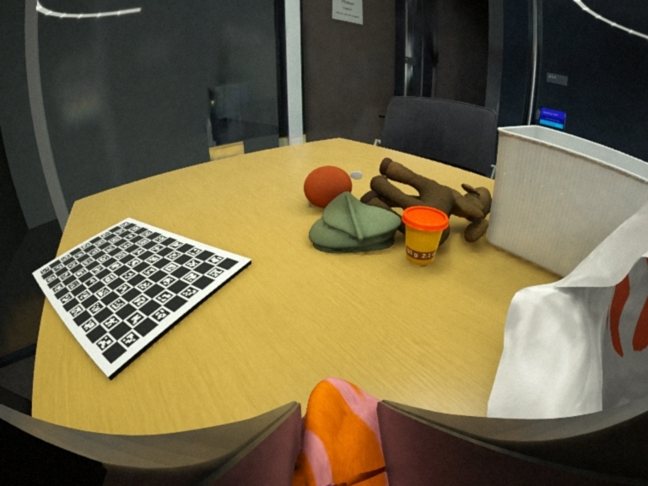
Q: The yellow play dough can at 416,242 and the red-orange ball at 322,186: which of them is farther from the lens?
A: red-orange ball
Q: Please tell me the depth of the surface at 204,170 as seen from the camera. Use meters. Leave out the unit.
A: 0.753
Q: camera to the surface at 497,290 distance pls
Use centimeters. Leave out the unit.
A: 30.6
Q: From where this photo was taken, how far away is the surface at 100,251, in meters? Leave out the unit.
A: 0.382
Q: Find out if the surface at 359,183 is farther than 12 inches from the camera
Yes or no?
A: yes
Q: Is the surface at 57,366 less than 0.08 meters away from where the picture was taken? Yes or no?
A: no
